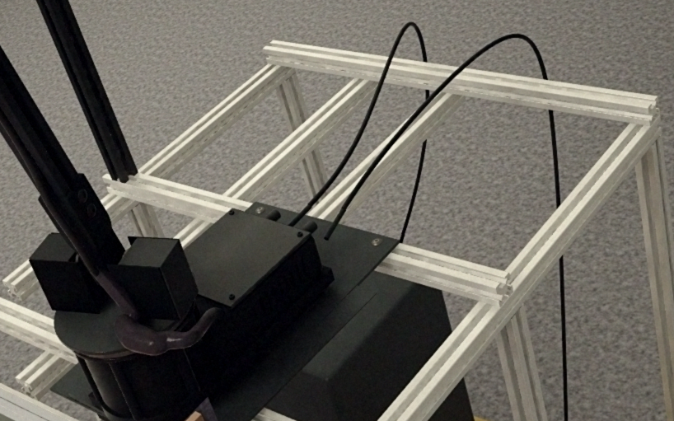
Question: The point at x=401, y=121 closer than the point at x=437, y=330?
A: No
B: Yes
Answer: A

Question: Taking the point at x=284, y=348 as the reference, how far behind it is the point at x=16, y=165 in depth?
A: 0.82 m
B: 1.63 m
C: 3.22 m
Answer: B

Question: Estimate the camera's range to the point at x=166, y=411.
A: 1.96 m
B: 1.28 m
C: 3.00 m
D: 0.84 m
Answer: D

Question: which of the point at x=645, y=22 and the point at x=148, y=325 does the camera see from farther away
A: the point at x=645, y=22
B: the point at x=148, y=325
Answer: A

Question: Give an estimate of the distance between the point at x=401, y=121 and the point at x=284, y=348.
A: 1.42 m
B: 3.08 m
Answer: A

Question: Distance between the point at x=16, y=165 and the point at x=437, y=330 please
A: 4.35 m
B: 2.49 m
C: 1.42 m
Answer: C

